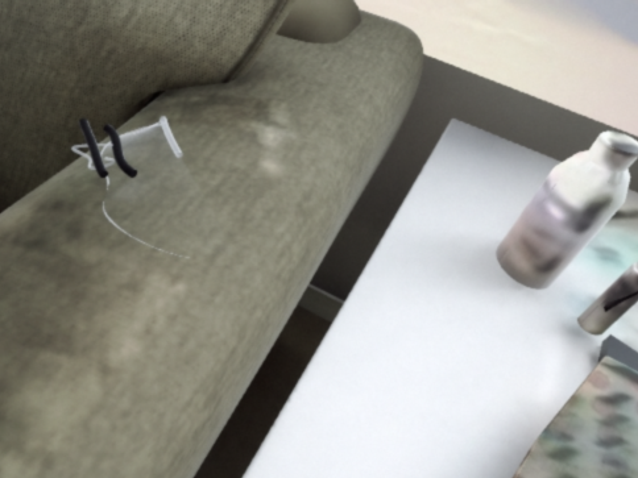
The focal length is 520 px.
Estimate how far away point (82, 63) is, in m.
0.49
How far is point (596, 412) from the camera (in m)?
0.38
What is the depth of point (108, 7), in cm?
46.2
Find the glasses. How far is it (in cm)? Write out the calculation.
Location: (140, 185)
Opposite edges: (104, 212), (188, 171)
Apparent span = √((188 - 104)² + (212 - 171)²) = 93 px
Actual span ≈ 6.8 cm
Distance from the camera = focal length · actual span / apparent span = 520 · 6.8 / 93 = 38.0 cm
